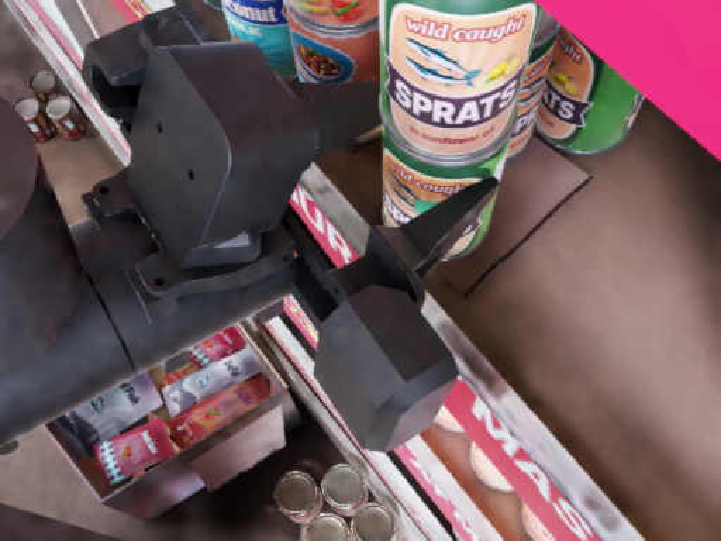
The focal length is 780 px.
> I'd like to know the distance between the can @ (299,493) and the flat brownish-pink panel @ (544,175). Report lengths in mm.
A straight line from the can @ (299,493) to the flat brownish-pink panel @ (544,175) would be 855 millimetres long.
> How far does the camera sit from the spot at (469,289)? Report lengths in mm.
Looking through the camera, the spot at (469,289) is about 366 millimetres away.
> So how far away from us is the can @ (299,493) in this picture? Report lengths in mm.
The can @ (299,493) has a depth from the camera of 1139 millimetres.
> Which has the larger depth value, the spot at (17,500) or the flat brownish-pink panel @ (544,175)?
Of the spot at (17,500) and the flat brownish-pink panel @ (544,175), the more distant from the viewpoint is the spot at (17,500).
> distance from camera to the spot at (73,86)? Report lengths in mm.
The camera's distance to the spot at (73,86) comes out to 1452 millimetres.
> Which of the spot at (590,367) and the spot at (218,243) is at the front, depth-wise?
Between the spot at (590,367) and the spot at (218,243), the one more in the foreground is the spot at (218,243).
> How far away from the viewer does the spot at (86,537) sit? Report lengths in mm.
The scene depth at the spot at (86,537) is 950 millimetres.
